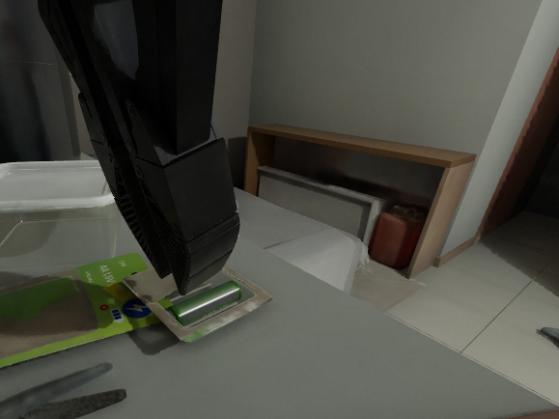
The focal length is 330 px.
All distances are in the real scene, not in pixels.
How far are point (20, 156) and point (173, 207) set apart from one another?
1.077 ft

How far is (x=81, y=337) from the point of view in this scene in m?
0.153

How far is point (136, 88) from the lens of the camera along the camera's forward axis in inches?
4.22

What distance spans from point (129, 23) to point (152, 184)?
0.160ft

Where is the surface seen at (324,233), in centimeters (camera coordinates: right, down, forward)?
(15.5, 11.3, 142.7)

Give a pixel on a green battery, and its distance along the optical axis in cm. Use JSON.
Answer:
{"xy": [187, 310], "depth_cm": 17.6}

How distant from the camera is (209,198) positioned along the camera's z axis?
12.0cm

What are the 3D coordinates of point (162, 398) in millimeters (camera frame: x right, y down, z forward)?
(-55, 88, 134)

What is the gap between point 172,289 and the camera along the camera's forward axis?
0.623 ft

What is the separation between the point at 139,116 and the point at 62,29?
0.045 metres

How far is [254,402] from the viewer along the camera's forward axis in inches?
5.61

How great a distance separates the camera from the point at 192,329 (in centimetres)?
16.0

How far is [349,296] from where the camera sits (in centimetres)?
23.8

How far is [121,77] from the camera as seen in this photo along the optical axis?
103 mm
